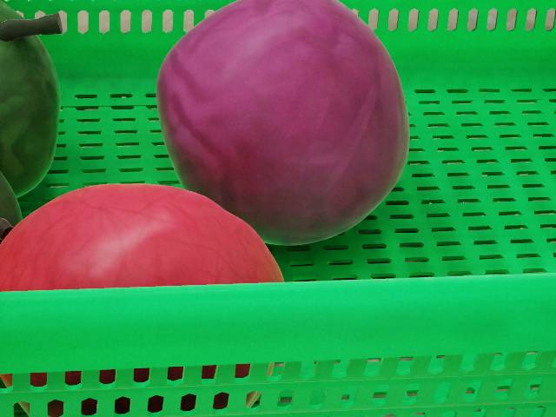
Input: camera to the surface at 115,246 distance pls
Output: 35.6cm
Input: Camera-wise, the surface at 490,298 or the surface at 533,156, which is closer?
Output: the surface at 490,298
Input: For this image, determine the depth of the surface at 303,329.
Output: 30.4cm
